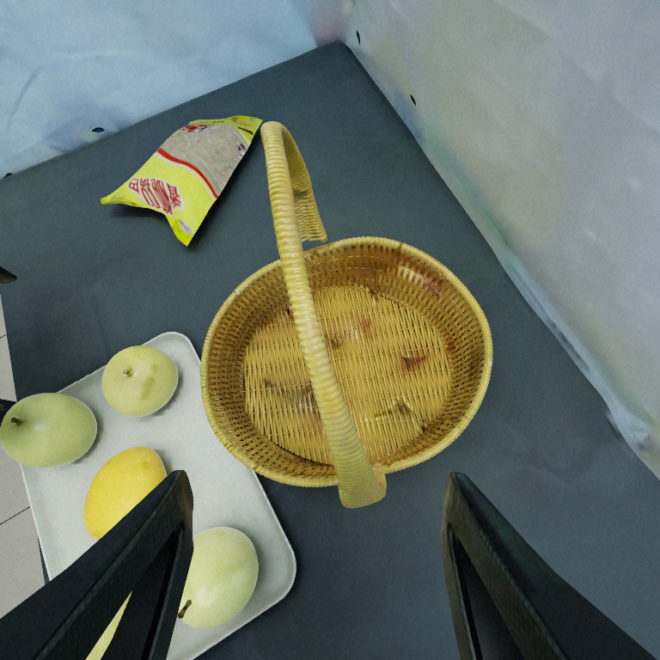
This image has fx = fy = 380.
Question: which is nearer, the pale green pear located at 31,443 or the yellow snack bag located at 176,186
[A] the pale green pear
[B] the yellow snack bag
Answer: A

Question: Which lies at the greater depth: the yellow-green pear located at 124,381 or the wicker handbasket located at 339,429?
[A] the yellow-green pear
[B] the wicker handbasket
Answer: A

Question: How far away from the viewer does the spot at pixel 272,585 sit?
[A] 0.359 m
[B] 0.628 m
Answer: A

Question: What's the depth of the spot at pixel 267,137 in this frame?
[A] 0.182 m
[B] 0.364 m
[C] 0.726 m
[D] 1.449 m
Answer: A

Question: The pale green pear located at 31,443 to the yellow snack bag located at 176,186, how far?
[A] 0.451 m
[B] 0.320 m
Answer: B

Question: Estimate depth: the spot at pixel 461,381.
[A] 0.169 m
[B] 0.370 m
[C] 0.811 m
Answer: B

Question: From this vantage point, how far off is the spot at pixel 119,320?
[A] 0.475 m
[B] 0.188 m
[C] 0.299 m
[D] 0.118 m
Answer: A

